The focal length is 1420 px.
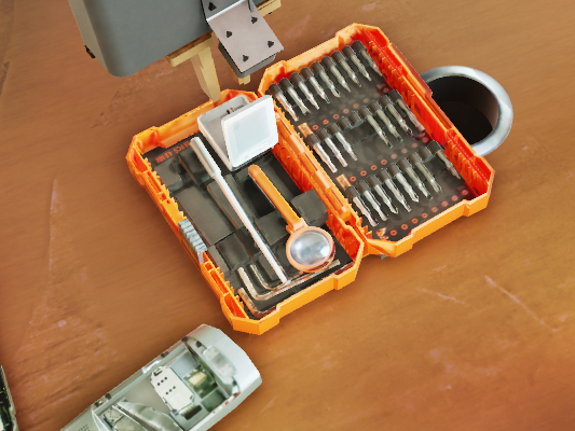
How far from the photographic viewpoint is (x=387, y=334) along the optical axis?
0.795m

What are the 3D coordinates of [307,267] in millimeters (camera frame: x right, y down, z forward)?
(11, 29, 795)

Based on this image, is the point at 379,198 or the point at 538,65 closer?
the point at 379,198

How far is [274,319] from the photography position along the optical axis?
30.99 inches

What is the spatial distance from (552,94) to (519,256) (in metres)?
0.116

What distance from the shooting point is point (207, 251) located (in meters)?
0.812

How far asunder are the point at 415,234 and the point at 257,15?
0.514 ft

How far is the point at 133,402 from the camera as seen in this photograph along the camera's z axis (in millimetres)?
769

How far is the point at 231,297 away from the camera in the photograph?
791mm

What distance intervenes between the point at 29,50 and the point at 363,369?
0.302 meters

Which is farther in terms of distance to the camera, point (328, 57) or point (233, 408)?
point (328, 57)

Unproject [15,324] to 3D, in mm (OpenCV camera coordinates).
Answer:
(-154, 62, 805)

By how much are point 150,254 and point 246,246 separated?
2.29 inches

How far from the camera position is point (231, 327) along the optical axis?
0.800 metres

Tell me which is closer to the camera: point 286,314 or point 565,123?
point 286,314

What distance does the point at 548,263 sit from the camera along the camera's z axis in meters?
0.814

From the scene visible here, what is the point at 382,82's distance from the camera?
2.864ft

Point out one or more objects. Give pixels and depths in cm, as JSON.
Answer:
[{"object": "small translucent box", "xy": [237, 149], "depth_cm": 81.7}, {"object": "hex key", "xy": [282, 290], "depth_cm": 80.2}, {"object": "silver extension bar", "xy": [250, 226], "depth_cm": 80.3}, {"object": "orange magnifier", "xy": [303, 242], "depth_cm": 80.3}]
